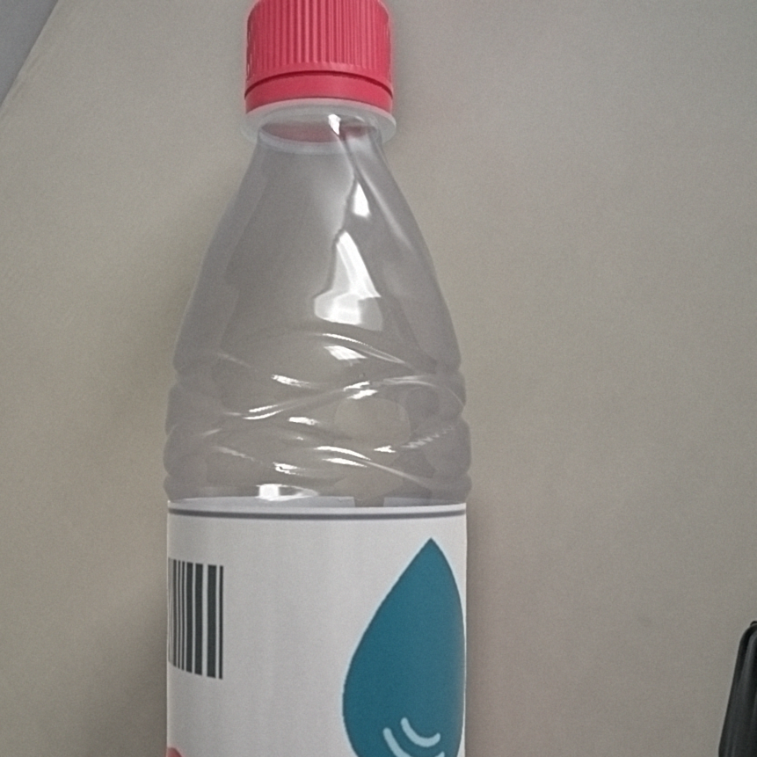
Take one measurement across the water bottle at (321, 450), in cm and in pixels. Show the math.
True span ≈ 6.0 cm
Endpoints: (162, 450), (471, 450)
Span in pixels = 471 − 162 = 309 px
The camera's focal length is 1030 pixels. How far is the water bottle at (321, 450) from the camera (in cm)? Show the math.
Distance = focal length × true span / span in pixels = 1030 × 6.0 / 309 = 20.0 cm
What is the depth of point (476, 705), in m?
0.229
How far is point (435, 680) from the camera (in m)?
0.191
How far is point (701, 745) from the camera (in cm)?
21.0
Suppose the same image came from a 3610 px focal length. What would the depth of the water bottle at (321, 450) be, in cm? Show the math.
Distance = focal length × true span / span in pixels = 3610 × 6.0 / 309 = 70.1 cm
